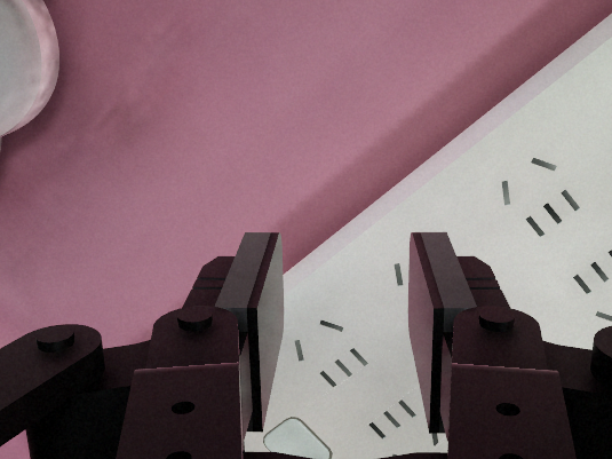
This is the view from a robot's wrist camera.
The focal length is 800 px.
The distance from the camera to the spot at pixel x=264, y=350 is 132 mm.
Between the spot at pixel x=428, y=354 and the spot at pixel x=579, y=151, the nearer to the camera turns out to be the spot at pixel x=428, y=354.
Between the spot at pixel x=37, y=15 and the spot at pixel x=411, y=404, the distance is 174 mm.
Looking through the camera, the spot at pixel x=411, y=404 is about 268 mm away.
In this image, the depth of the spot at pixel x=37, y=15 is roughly 251 mm.
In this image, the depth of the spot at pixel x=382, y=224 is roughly 248 mm.
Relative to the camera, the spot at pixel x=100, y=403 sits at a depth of 109 mm.
